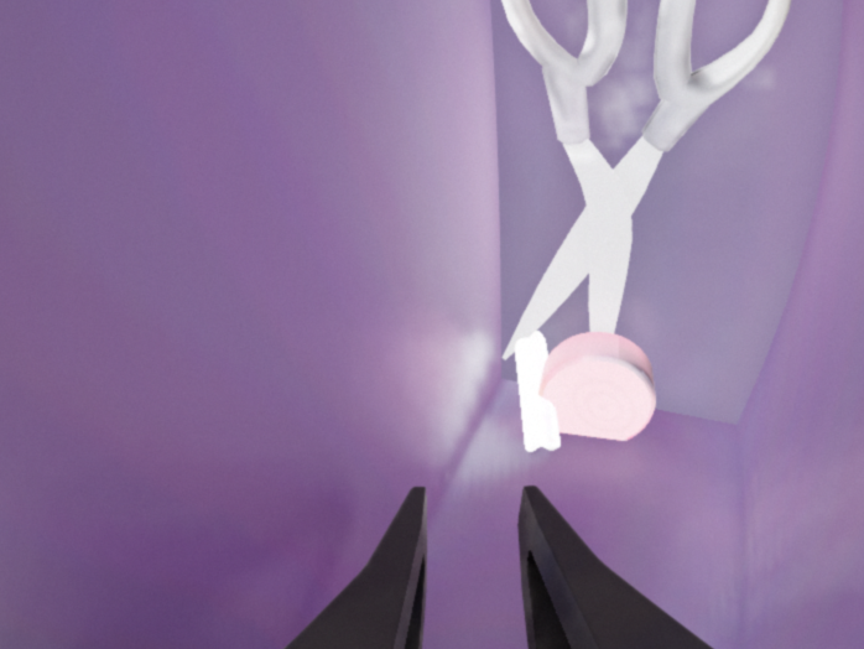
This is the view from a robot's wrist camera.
- hand lined up w/ the pink round case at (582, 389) to within 2.4 cm? Reply YES or NO.
- NO
- is the gripper right of the spot at (514, 367)
Reply YES or NO.
- NO
- How far do the fingertips need to slide left or right to match up with the spot at (714, 164)?
- 8.4 cm right
- Does the spot at (472, 442) lie closer than 11 cm to the tips of the claw? Reply YES or NO.
- YES
- Need the vertical delta between the gripper's pointing axis and the spot at (714, 164) in tool coordinates.
- 7.5 cm up
- Moving forward 20 cm along where it's aimed, does the hand stay short of the spot at (514, 367)? Reply YES or NO.
- NO
